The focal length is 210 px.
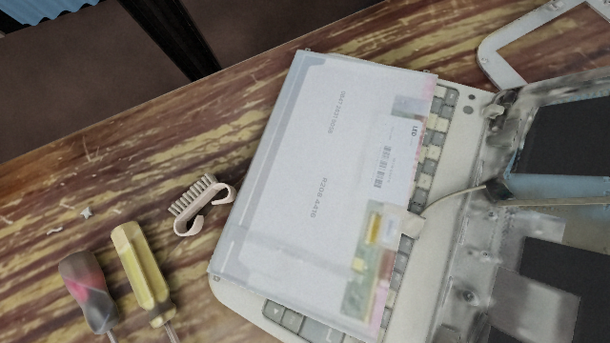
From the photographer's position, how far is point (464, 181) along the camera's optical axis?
0.571 feet

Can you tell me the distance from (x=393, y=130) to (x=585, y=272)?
0.457ft

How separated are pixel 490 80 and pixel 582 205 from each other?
6.02 inches

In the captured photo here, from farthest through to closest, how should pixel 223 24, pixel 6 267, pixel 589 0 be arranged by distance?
pixel 223 24 → pixel 589 0 → pixel 6 267

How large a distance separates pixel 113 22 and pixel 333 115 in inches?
71.76

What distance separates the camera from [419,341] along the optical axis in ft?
0.492

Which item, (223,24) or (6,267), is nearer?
(6,267)

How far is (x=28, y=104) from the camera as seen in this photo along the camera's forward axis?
3.833ft

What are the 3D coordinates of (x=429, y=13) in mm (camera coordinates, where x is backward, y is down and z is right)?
(-245, -186, 147)

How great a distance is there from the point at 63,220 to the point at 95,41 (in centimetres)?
166.2

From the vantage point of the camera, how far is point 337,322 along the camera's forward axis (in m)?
0.155

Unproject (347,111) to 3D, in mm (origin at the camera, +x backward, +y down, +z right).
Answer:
(-198, -57, 40)

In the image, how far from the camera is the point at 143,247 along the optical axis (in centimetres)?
18.9

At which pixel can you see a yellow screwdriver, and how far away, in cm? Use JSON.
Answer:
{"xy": [142, 273], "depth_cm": 17.7}

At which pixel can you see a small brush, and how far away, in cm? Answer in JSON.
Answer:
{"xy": [208, 184], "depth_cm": 19.6}

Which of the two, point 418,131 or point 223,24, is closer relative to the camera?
point 418,131

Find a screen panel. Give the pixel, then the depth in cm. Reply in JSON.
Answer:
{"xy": [312, 190], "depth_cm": 18.2}

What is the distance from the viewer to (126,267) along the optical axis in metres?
0.179

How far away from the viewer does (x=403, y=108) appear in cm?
19.2

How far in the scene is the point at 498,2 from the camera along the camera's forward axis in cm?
24.3
